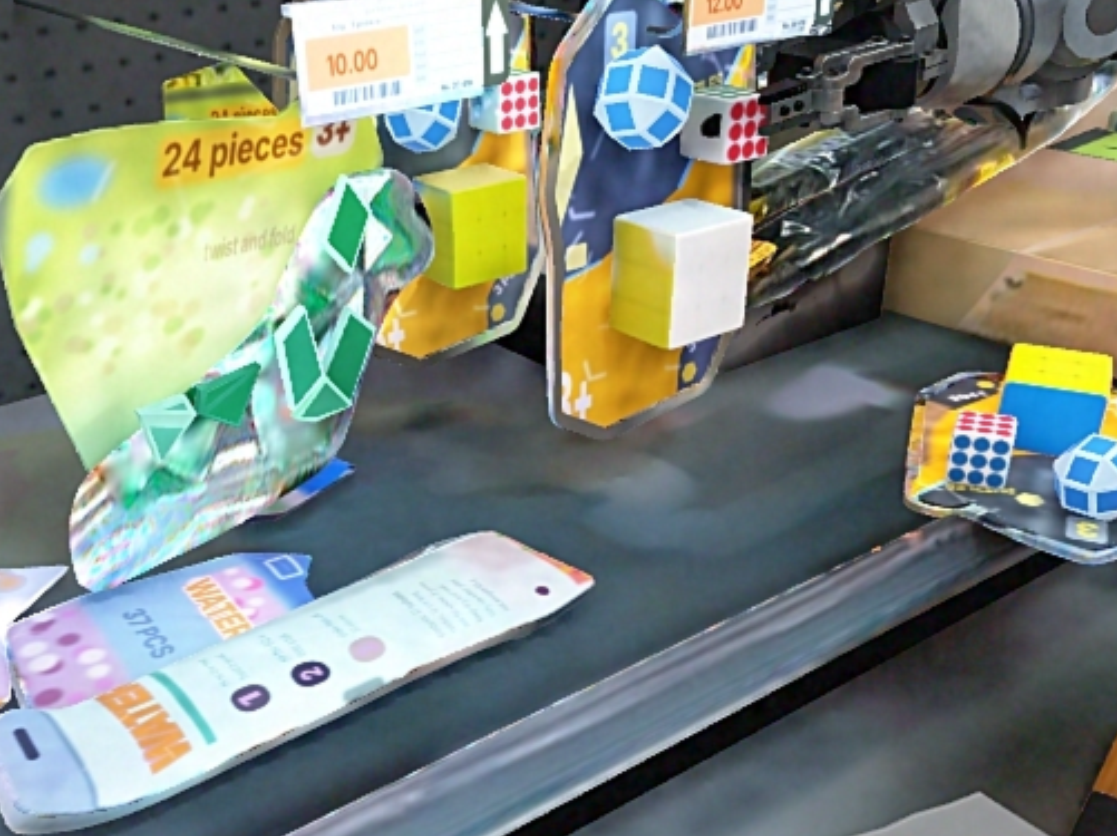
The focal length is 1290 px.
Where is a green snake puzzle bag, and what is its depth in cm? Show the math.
Pixel: (137, 268)
Edges: (184, 120), (277, 498)
Apparent size = sqrt((277 - 184)**2 + (498 - 120)**2) = 389 px
Real size ~ 18.9 cm
Distance = focal length * real size / apparent size = 1290 * 18.9 / 389 = 62.7 cm
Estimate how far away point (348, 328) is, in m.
0.637
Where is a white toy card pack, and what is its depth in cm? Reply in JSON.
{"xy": [59, 763], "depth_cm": 49.8}
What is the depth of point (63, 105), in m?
0.830
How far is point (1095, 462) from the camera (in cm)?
66.4
